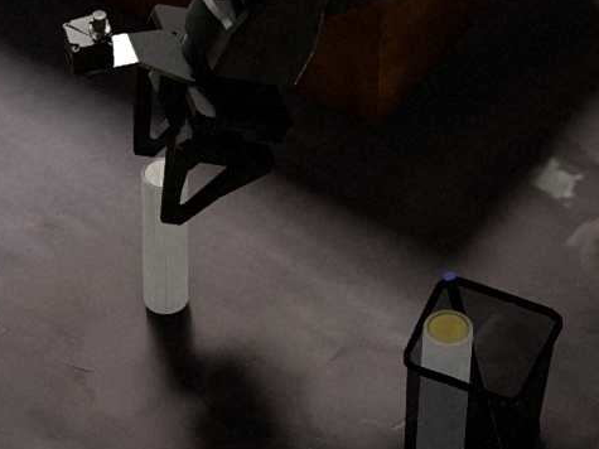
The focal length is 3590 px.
What's the camera's distance to point (458, 30)?
A. 3.7 feet
B. 8.0 feet
B
what is distance of point (381, 69) to the camera
A. 7.7 feet
B. 4.1 feet
A
i need the depth for point (197, 53)
A. 7.0 feet
B. 13.8 feet
A
What's the distance from my viewpoint to point (261, 80)?
A. 6.9 feet
B. 3.6 feet
A
Any idea how far point (357, 57) is from point (197, 53)?
A. 2.5 feet
B. 1.4 feet
C. 0.8 feet
C
